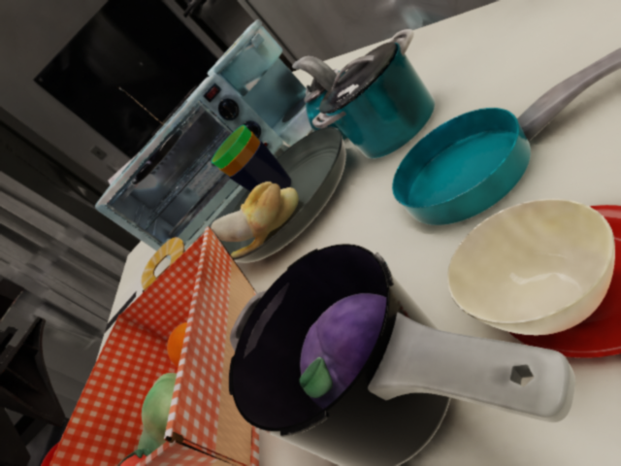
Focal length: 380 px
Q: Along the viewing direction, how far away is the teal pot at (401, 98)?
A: Somewhere near 42.0 centimetres.
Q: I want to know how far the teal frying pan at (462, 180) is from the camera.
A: Roughly 33.3 centimetres.
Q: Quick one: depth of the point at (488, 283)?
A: It's about 23.0 centimetres away.
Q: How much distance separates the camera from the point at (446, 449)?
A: Depth: 20.5 centimetres.
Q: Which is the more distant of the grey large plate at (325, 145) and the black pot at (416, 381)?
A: It's the grey large plate.
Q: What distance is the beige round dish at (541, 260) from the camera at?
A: It's about 22.4 centimetres away.
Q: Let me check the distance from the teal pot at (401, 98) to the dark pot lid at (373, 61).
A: They're about 5.3 centimetres apart.
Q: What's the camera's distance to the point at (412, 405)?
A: 19.1 centimetres from the camera.
